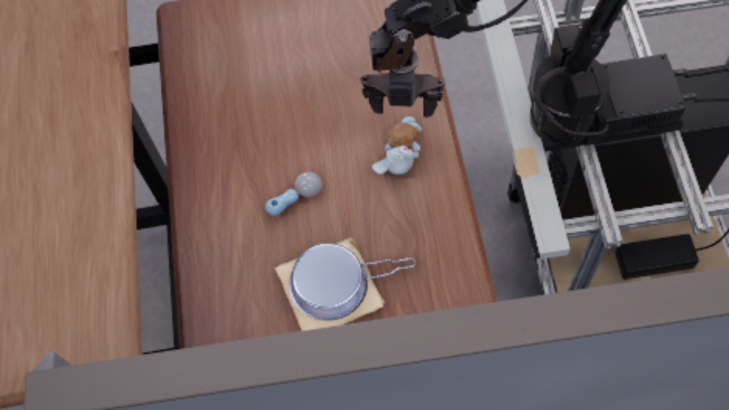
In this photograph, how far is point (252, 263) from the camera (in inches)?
43.41

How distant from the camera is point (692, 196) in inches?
43.58

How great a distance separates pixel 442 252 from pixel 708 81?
2.039 feet

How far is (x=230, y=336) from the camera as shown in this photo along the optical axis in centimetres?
106.0

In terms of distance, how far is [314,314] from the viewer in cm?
105.4

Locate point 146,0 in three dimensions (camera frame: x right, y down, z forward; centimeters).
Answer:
(-53.9, -50.5, 212.8)

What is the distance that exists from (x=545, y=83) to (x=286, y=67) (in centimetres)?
38.7

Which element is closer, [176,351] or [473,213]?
[176,351]

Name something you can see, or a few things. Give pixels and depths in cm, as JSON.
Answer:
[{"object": "silver metal pan", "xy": [337, 284], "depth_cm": 104.6}, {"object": "blue grey utensil", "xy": [310, 187], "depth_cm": 112.9}, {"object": "cloth", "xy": [373, 292], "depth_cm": 106.7}]

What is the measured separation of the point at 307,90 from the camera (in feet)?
4.000

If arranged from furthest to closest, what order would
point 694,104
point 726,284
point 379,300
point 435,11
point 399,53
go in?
point 694,104, point 379,300, point 399,53, point 435,11, point 726,284

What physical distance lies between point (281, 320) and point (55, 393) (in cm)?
31.9

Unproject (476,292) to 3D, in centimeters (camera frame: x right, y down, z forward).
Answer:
(14.1, 11.0, 106.7)

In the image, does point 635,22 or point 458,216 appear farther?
point 635,22

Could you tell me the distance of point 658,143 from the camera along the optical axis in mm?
1375

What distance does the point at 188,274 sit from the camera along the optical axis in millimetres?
1101

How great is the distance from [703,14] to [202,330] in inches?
60.21

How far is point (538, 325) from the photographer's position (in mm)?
807
